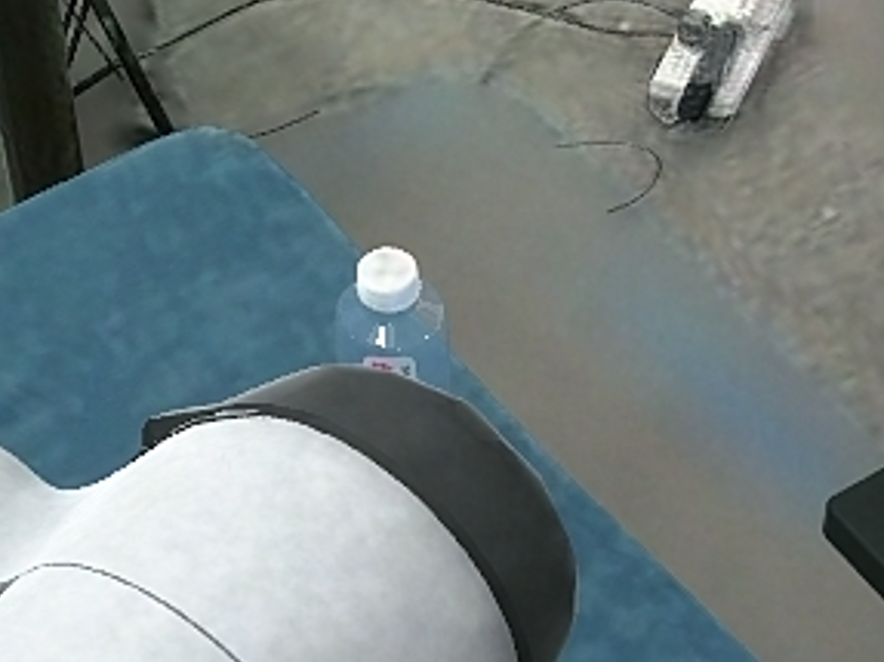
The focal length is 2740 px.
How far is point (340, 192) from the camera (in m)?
2.711
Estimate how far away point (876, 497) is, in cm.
201.6
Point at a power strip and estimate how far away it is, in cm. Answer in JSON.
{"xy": [691, 87], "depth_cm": 275.2}
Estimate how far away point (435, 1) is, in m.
2.899
